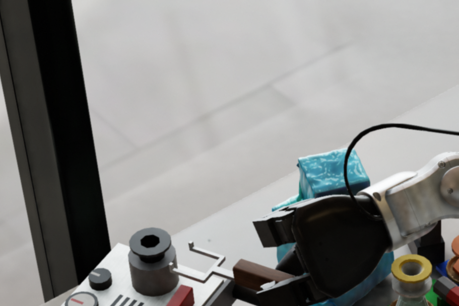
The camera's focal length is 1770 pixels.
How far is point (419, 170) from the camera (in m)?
1.590
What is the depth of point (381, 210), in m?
1.547
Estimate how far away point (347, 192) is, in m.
1.762
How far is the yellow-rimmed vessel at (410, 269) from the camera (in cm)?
177.0
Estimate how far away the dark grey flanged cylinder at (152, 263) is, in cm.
169.3
